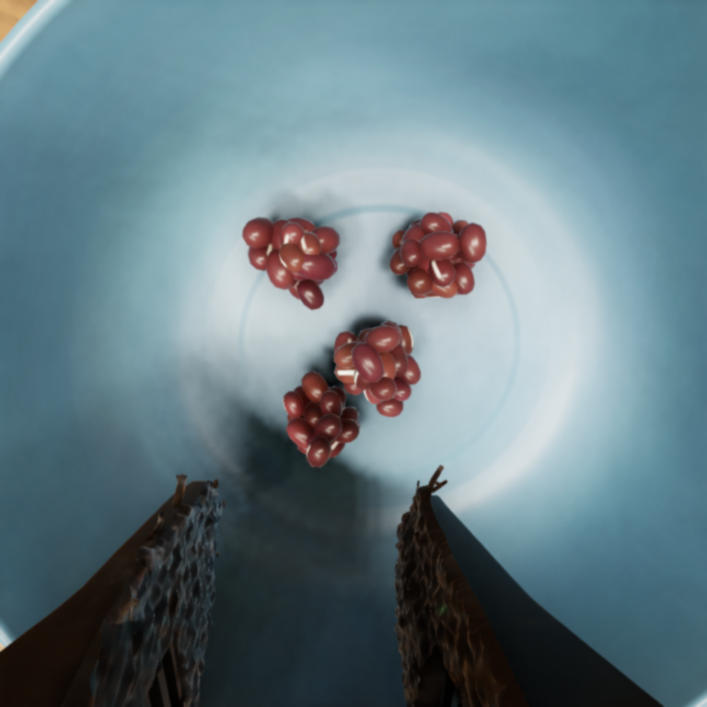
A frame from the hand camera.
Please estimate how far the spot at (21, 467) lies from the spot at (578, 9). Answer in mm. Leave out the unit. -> 135
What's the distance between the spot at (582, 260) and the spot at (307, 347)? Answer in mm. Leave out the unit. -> 79
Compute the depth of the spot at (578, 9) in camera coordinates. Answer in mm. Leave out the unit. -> 90
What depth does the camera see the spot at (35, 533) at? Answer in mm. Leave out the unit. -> 106
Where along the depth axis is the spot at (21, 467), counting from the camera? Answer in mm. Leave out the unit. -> 106
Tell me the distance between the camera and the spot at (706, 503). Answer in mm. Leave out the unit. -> 119
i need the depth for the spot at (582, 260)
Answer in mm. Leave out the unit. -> 142
